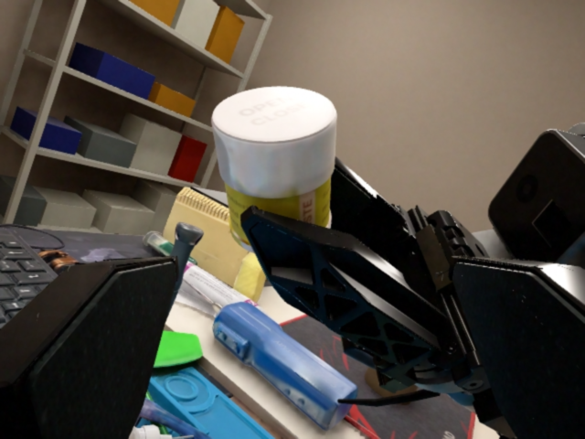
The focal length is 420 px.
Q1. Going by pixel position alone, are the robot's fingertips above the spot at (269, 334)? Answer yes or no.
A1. Yes

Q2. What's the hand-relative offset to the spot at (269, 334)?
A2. Left 2.4 cm; down 16.4 cm; forward 19.7 cm

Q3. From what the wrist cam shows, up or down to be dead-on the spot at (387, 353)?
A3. Down

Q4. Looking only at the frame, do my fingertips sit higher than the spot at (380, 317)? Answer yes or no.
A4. Yes

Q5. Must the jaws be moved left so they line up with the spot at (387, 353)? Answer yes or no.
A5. No

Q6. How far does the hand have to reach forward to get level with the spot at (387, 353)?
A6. Approximately 2.6 cm

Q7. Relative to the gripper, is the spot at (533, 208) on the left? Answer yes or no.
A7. No

